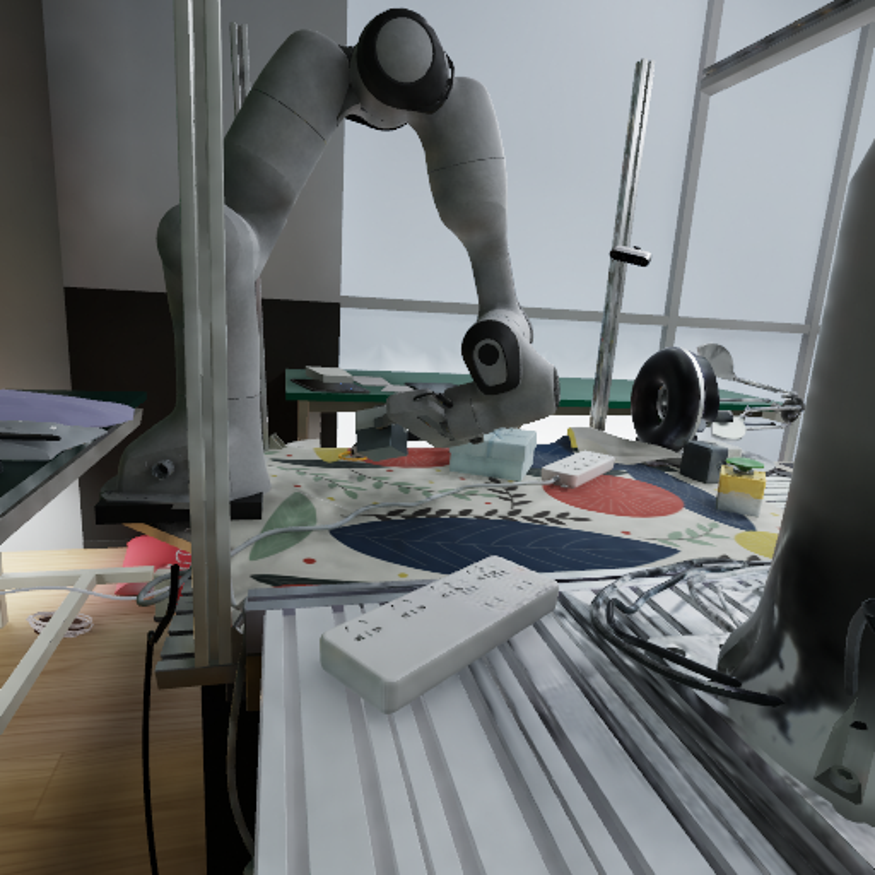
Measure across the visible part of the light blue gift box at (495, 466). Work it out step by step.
Real span ≈ 16.5 cm
Opposite edges: (449, 468), (531, 466)
Span in the image = √((531 − 449)² + (468 − 466)²) = 82 px
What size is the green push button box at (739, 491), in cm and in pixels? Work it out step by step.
Real span ≈ 9.5 cm
Opposite edges: (736, 512), (746, 458)
Span in the image = √((746 − 736)² + (512 − 458)²) = 55 px
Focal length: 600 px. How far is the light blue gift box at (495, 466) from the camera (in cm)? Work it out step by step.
Distance from the camera = focal length × real span / span in the image = 600 × 16.5 / 82 = 120.7 cm
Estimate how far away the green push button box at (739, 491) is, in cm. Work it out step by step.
Distance from the camera = focal length × real span / span in the image = 600 × 9.5 / 55 = 103.6 cm
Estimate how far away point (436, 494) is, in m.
1.01
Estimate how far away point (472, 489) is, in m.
1.08
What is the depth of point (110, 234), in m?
2.23
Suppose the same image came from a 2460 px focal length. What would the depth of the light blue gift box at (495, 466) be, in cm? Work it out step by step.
Distance from the camera = focal length × real span / span in the image = 2460 × 16.5 / 82 = 495.0 cm
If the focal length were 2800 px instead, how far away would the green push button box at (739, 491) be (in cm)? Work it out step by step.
Distance from the camera = focal length × real span / span in the image = 2800 × 9.5 / 55 = 483.6 cm
